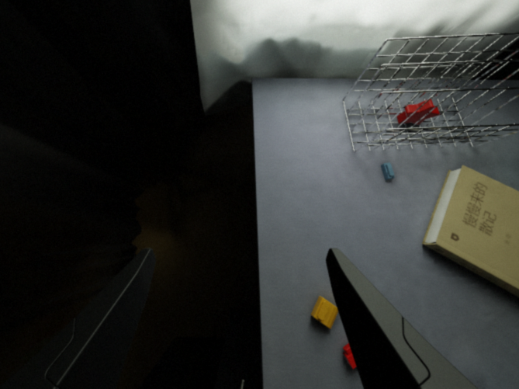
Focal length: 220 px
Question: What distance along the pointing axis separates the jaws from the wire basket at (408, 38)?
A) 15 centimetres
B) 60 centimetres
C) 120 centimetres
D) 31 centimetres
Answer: D)

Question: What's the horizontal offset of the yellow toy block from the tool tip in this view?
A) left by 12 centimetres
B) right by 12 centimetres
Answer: B)

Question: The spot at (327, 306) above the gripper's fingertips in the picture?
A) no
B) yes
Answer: A)

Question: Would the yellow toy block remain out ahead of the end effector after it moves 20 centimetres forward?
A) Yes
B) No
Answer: B)

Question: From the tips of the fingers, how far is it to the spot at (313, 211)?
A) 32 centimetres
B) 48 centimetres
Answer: A)

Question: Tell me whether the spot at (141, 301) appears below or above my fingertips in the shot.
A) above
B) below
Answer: B)

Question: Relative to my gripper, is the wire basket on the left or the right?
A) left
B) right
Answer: B)

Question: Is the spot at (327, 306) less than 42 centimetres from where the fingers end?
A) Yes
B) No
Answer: A)

